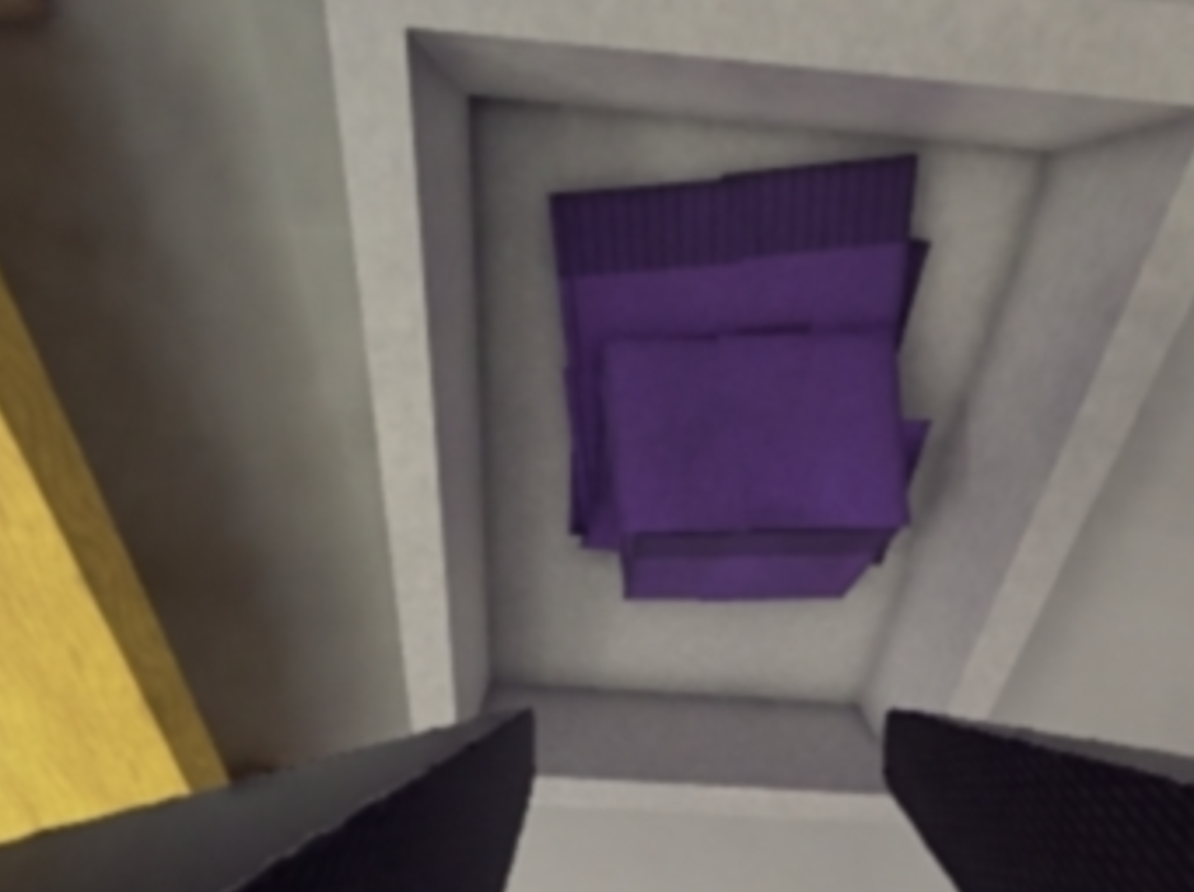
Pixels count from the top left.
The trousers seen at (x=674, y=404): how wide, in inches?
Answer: 6 in
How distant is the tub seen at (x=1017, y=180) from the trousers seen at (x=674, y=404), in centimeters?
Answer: 17 cm
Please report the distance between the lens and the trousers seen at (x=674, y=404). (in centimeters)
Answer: 24 cm
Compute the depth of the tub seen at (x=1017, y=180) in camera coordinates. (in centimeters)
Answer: 23 cm
